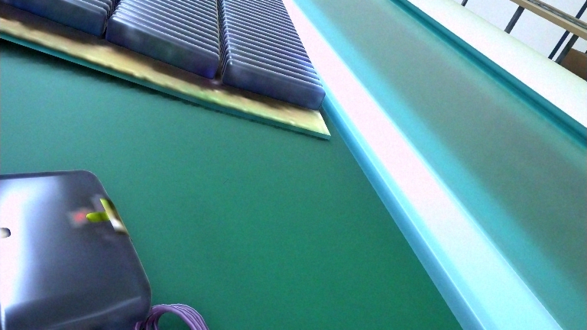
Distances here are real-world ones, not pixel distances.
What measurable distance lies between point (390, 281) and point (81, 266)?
172 mm

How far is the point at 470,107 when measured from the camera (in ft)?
2.085

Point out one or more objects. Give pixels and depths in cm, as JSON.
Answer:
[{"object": "beige board", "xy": [87, 54], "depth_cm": 34.7}]

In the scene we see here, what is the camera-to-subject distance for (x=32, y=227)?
18.2 cm

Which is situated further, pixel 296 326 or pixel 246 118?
pixel 246 118

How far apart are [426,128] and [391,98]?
64 millimetres

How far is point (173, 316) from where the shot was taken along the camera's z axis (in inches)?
8.03

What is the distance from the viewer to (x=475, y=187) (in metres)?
0.422

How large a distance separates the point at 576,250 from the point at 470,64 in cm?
56.0

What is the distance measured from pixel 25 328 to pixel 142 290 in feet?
0.130

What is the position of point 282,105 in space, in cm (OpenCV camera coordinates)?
(-1.0, -5.2, 41.6)

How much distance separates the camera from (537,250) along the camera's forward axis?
0.367 metres

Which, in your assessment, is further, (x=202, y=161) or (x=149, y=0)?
(x=149, y=0)

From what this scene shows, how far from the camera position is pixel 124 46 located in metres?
0.381

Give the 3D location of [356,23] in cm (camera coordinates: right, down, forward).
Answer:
(10.8, -24.2, 81.4)

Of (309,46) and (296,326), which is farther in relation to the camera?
(309,46)

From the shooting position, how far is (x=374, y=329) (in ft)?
0.791

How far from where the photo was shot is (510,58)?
40.99 inches
